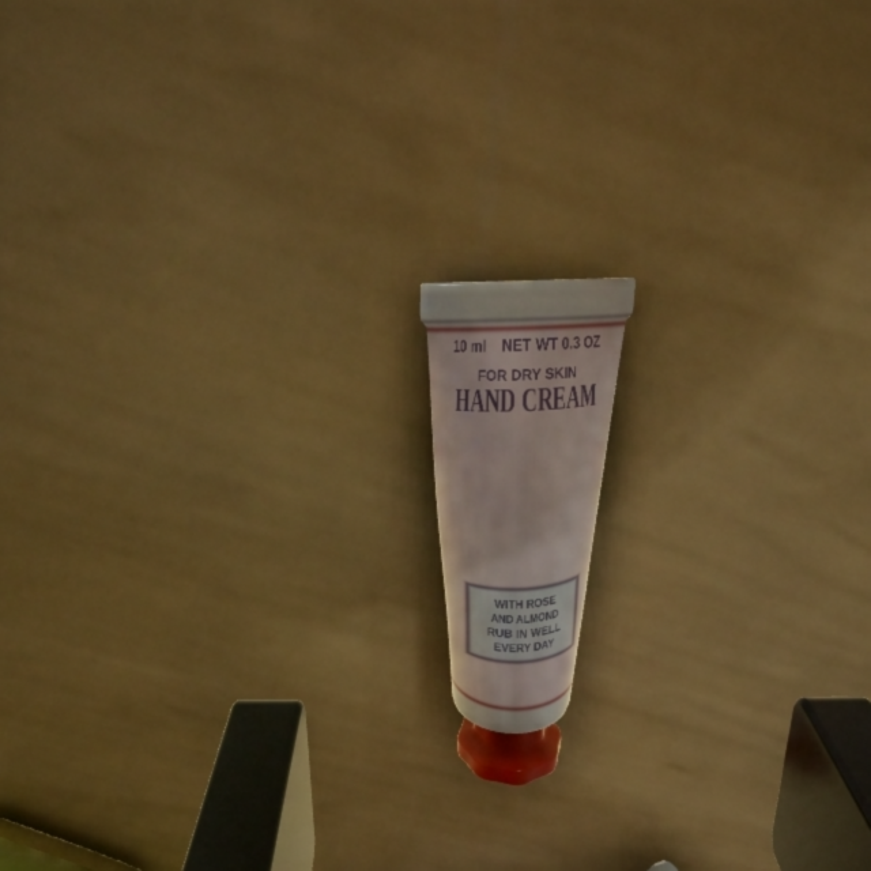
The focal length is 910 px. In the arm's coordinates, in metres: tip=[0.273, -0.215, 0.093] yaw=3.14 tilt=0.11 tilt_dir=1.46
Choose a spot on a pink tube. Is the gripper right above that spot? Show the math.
Pink tube: pixel (553, 377)
Going straight down, the gripper lands at: (518, 554)
Offset right in the image ≈ 0.004 m
Offset up in the image ≈ 0.024 m
Image right, in the arm's axes = (cos(yaw), sin(yaw)) = (cos(3.14), sin(3.14)) = (-1.000, 0.002)
Image up, in the arm's axes = (-sin(yaw), cos(yaw)) = (-0.002, -1.000)
Move = offset right × image right + offset up × image up = 0.004 × (-1.000, 0.002) + 0.024 × (-0.002, -1.000) = (-0.004, -0.024) m
Goal = tip + move = (0.273, -0.215) + (-0.004, -0.024) = (0.269, -0.239) m
Length of the move = √((-0.004)² + (-0.024)²) = 0.024 m
Lined up (within 0.02 m)? 0.024 ≥ 0.02, so no
